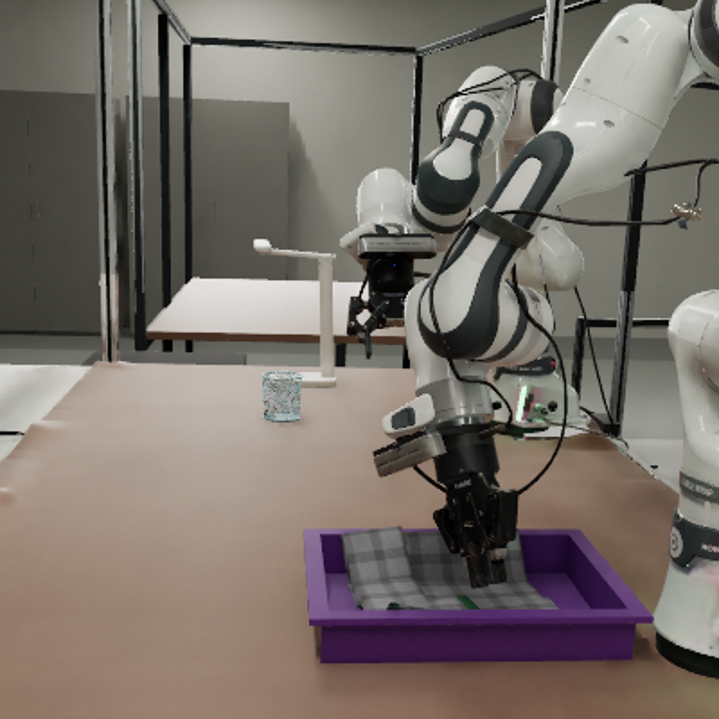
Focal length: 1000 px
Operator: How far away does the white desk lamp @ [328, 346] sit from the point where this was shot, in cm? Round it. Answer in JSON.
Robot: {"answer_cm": 257}
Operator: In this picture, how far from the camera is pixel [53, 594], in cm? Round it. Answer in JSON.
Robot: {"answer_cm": 125}
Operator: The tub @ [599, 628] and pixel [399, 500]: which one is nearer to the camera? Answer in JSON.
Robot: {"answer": "tub @ [599, 628]"}
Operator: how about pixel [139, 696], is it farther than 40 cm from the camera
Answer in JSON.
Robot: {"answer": true}
